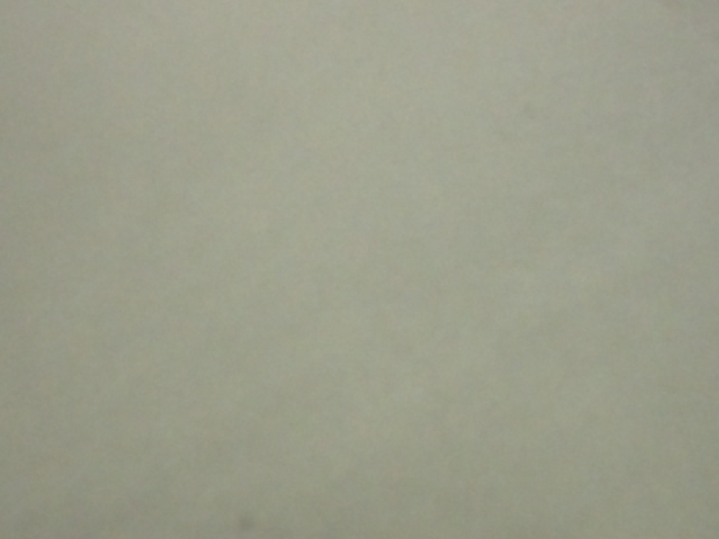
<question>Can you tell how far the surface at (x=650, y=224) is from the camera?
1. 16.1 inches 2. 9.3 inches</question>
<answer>2</answer>
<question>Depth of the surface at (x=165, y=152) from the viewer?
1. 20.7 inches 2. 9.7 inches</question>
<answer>2</answer>
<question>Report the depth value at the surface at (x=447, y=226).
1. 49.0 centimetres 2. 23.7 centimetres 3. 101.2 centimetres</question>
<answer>2</answer>
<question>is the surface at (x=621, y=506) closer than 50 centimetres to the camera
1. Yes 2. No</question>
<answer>1</answer>
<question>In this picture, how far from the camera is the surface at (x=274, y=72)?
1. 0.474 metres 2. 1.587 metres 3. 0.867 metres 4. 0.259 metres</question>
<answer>4</answer>
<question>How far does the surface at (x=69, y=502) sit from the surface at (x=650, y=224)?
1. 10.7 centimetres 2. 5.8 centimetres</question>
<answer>1</answer>
